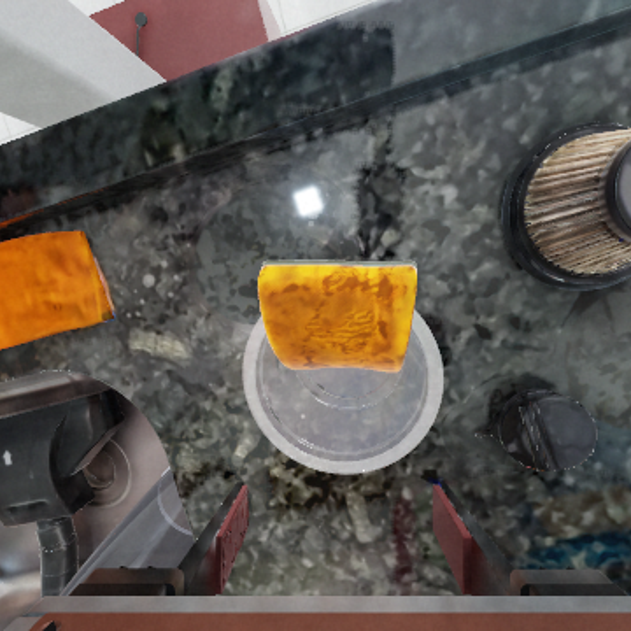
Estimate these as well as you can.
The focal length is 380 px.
**Question:** Estimate how far from the lens the orange yellow sponge is. Use centimeters. Roughly is fine.
**Answer:** Approximately 18 centimeters.

**Question:** Depth of the black vacuum floor nozzle from the viewer in centimeters? Roughly is fine.
**Answer:** Approximately 44 centimeters.

**Question:** Is the width of the orange yellow sponge above 20 centimeters?
**Answer:** Nope.

**Question:** Is the small dark gray cap or is the pleated vacuum filter the farther one from the camera?
**Answer:** The small dark gray cap.

